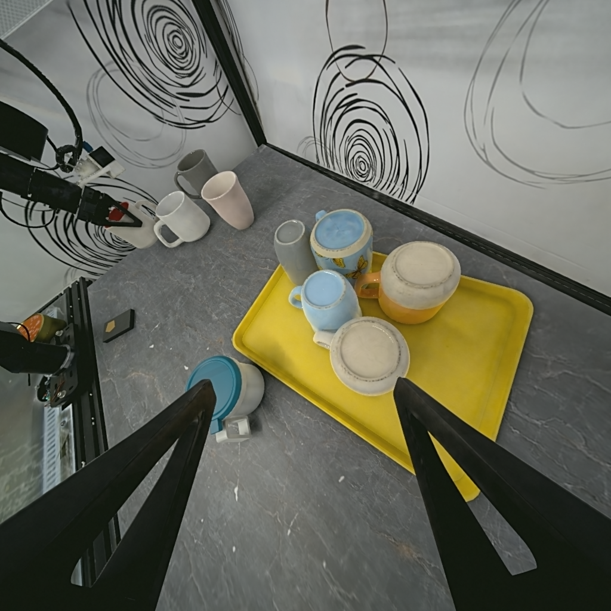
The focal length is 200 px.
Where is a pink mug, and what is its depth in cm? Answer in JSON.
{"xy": [227, 201], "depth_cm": 41.7}
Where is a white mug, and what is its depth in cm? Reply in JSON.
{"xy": [183, 223], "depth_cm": 48.1}
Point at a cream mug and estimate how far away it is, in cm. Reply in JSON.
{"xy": [362, 341], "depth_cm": 22.0}
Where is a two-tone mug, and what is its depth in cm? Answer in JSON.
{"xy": [401, 280], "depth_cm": 23.2}
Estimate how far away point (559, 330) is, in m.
0.251
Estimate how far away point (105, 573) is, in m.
0.062
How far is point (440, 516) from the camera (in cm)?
7.2
